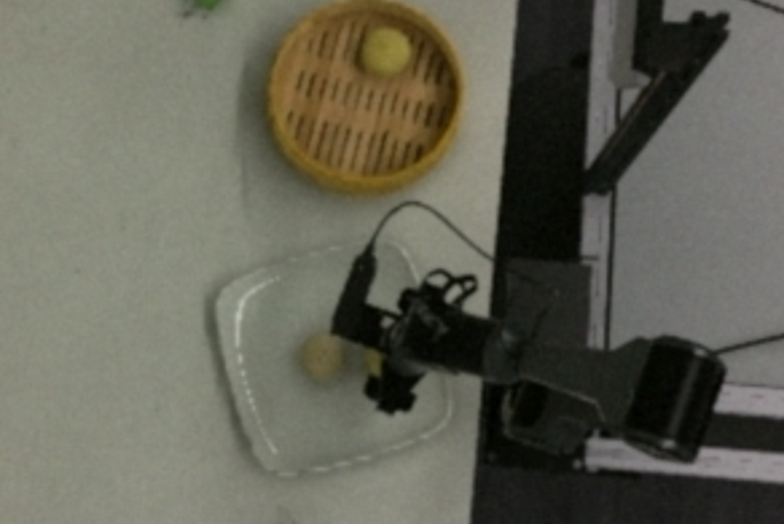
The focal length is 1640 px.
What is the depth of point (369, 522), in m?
1.798
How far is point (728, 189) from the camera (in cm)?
187.9
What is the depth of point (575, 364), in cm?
142.7
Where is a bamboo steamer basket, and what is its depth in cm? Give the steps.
Location: (382, 17)
Edges: (268, 96), (464, 96)
Apparent size = 464 - 268 = 196 px
Real size ~ 22.1 cm
Depth = focal length * real size / apparent size = 1640 * 22.1 / 196 = 184.9 cm
